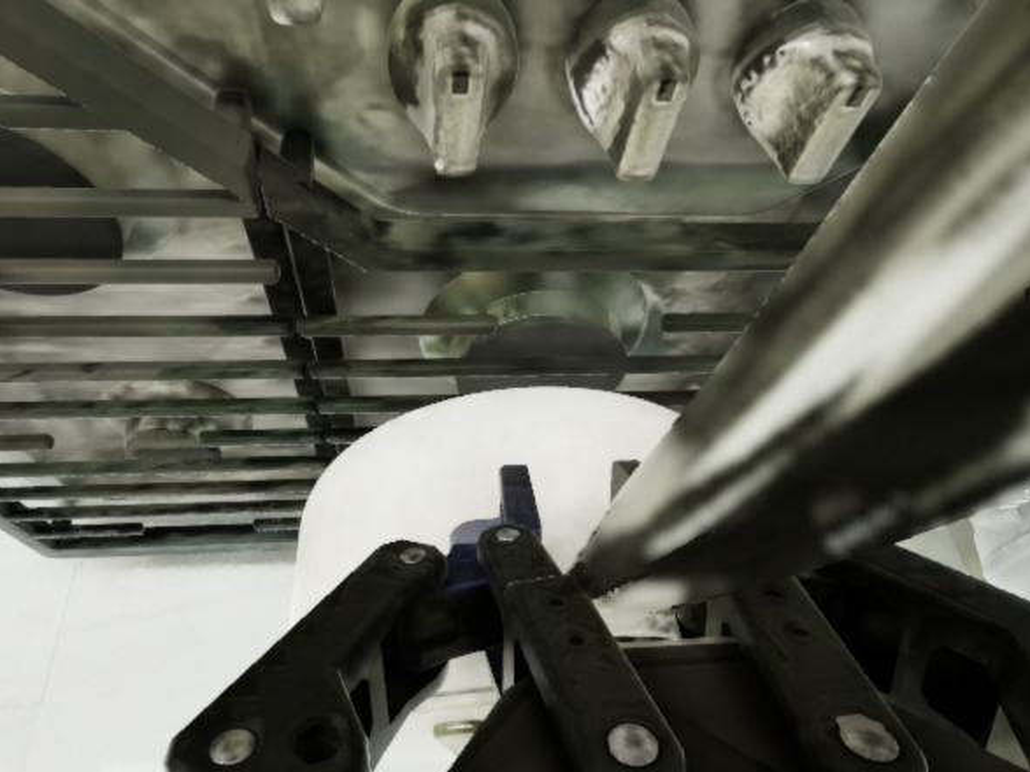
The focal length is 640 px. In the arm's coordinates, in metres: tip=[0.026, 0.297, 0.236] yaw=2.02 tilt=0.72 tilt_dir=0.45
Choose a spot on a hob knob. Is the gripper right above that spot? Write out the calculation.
Hob knob: at (441, 64)
Spot straight below the gripper: (514, 119)
Error right in the image ≈ -0.029 m
Error up in the image ≈ 0.048 m
Image right, in the arm's axes = (cos(yaw), sin(yaw)) = (cos(2.02), sin(2.02)) = (-0.434, 0.901)
Image up, in the arm's axes = (-sin(yaw), cos(yaw)) = (-0.901, -0.434)
Move = error right × image right + error up × image up = -0.029 × (-0.434, 0.901) + 0.048 × (-0.901, -0.434) = (-0.031, -0.047) m
New position = tip + move = (0.026, 0.297) + (-0.031, -0.047) = (-0.005, 0.250) m
Distance to move = √((-0.031)² + (-0.047)²) = 0.056 m
Lined up (within 0.02 m)? 0.056 ≥ 0.02, so no
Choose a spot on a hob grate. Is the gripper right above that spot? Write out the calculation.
Hob grate: at (451, 243)
Spot straight below the gripper: (514, 119)
Error right in the image ≈ -0.026 m
Error up in the image ≈ -0.029 m
Image right, in the arm's axes = (cos(yaw), sin(yaw)) = (cos(2.02), sin(2.02)) = (-0.434, 0.901)
Image up, in the arm's axes = (-sin(yaw), cos(yaw)) = (-0.901, -0.434)
Move = error right × image right + error up × image up = -0.026 × (-0.434, 0.901) + (-0.029) × (-0.901, -0.434) = (0.037, -0.011) m
New position = tip + move = (0.026, 0.297) + (0.037, -0.011) = (0.063, 0.286) m
Distance to move = √(0.037² + (-0.011)²) = 0.039 m
Lined up (within 0.02 m)? 0.039 ≥ 0.02, so no
